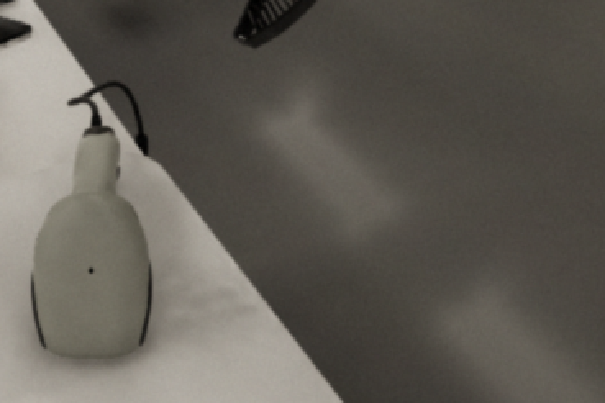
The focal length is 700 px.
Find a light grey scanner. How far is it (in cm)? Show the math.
Position in the image: (109, 256)
Endpoints: (37, 236), (145, 236)
Apparent span = 145 - 37 = 108 px
Actual span ≈ 6.0 cm
Depth = focal length · actual span / apparent span = 700 · 6.0 / 108 = 38.9 cm
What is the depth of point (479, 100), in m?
2.006
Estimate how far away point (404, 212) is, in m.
1.647
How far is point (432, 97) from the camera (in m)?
2.001
